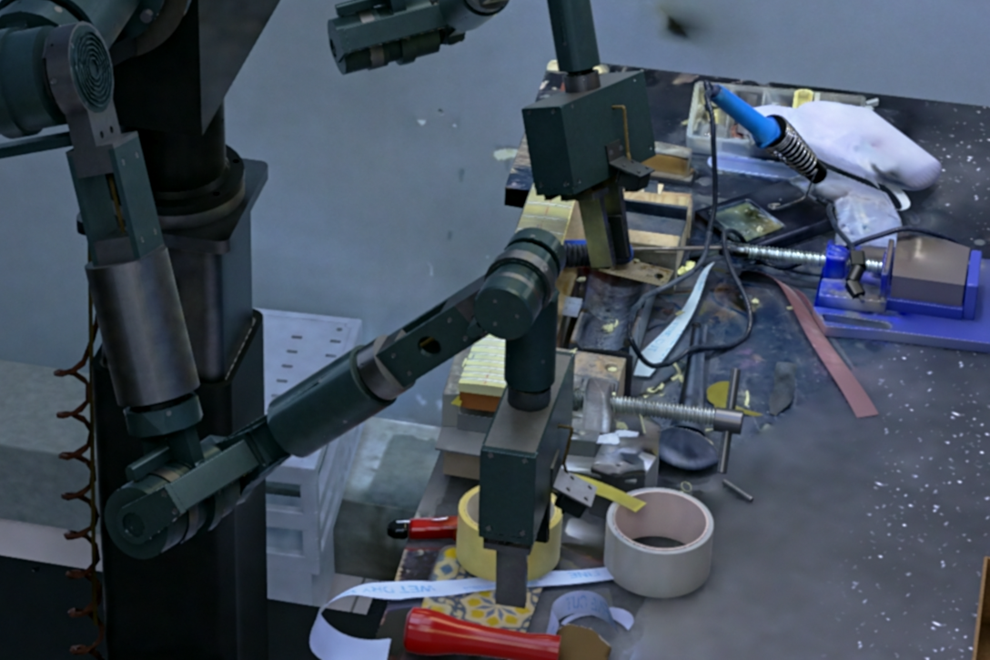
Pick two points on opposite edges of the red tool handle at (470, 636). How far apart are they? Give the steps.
True span ≈ 13.0 cm
Edges: (404, 629), (560, 646)
Span in the image = √((560 - 404)² + (646 - 629)²) = 157 px
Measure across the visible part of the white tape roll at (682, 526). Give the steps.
True span ≈ 9.2 cm
Edges: (605, 539), (711, 546)
Span in the image = √((711 - 605)² + (546 - 539)²) = 106 px
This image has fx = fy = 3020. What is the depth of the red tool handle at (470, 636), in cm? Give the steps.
Depth = focal length × true span / span in the image = 3020 × 13.0 / 157 = 250.1 cm
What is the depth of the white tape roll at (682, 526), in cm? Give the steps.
Depth = focal length × true span / span in the image = 3020 × 9.2 / 106 = 262.1 cm
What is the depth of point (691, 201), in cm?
309.8
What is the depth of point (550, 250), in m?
2.27
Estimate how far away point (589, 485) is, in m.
2.39
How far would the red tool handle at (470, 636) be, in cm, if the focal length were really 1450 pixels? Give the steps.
Depth = focal length × true span / span in the image = 1450 × 13.0 / 157 = 120.1 cm
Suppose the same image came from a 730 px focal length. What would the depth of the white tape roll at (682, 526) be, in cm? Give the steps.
Depth = focal length × true span / span in the image = 730 × 9.2 / 106 = 63.4 cm
